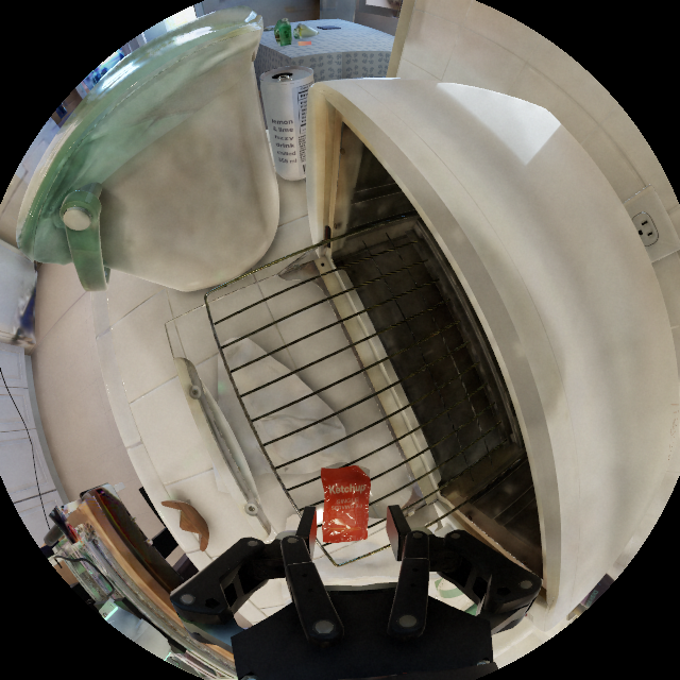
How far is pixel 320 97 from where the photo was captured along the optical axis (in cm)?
7.7

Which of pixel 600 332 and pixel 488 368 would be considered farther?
pixel 488 368

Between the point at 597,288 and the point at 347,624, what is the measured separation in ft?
0.51

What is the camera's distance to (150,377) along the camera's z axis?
238 millimetres

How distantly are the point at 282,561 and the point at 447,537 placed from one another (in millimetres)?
80

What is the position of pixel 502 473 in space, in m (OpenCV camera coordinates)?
(0.151, 0.125, 0.178)

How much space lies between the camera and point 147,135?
65 mm

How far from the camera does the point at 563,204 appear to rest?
0.231 feet

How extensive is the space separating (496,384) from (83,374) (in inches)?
80.89

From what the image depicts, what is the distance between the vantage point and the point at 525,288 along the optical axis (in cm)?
6.0

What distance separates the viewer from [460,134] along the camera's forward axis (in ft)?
0.23

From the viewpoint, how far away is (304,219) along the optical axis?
280mm

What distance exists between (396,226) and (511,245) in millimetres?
188

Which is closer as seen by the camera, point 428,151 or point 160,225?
point 428,151

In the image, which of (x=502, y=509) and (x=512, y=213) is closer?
(x=512, y=213)

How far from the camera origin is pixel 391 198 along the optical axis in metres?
0.17

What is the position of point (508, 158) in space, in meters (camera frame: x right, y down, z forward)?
(0.072, -0.078, 0.071)

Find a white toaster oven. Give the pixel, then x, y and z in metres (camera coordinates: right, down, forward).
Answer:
[460,389], at (0.125, 0.051, 0.237)

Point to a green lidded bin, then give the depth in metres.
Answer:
(200, 169), 0.110 metres
